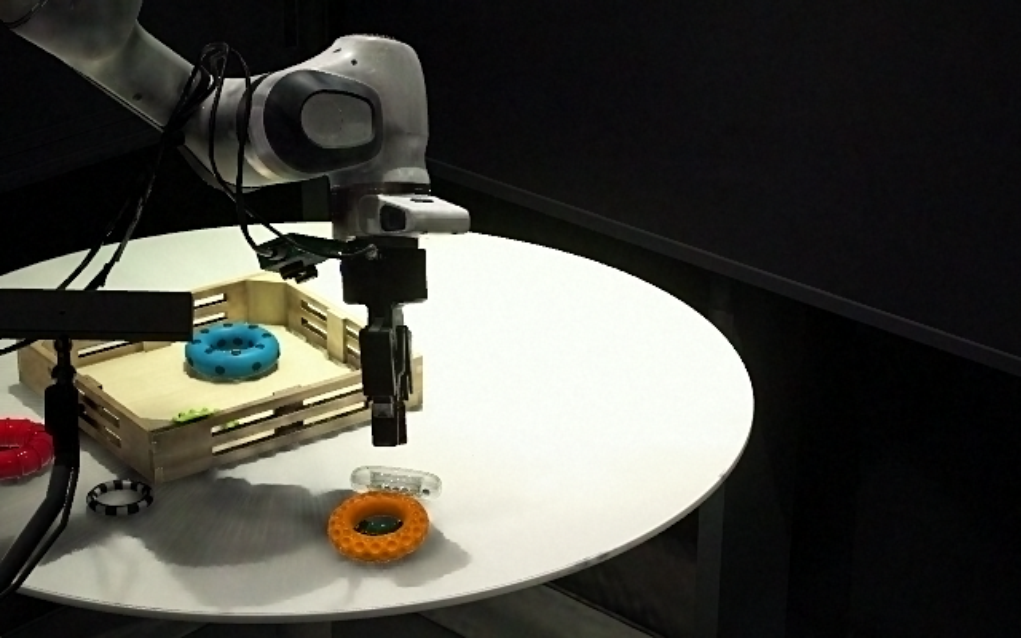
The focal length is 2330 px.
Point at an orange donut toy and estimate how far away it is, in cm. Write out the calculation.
Pixel: (404, 543)
Opposite edges: (328, 527), (429, 527)
Apparent size = 429 − 328 = 101 px
Actual size ≈ 8.8 cm
Distance from the camera = focal length × actual size ÷ apparent size = 2330 × 8.8 ÷ 101 = 203.0 cm
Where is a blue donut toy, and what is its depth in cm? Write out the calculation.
Pixel: (204, 356)
Opposite edges: (185, 351), (280, 351)
Apparent size = 280 − 185 = 95 px
Actual size ≈ 9.6 cm
Distance from the camera = focal length × actual size ÷ apparent size = 2330 × 9.6 ÷ 95 = 235.5 cm
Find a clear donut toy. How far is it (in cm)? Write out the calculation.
Pixel: (393, 479)
Opposite edges: (351, 476), (441, 488)
Apparent size = √((441 − 351)² + (488 − 476)²) = 91 px
Actual size ≈ 8.1 cm
Distance from the camera = focal length × actual size ÷ apparent size = 2330 × 8.1 ÷ 91 = 207.4 cm
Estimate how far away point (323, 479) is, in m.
2.157
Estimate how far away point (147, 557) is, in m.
2.019
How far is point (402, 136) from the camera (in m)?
2.019
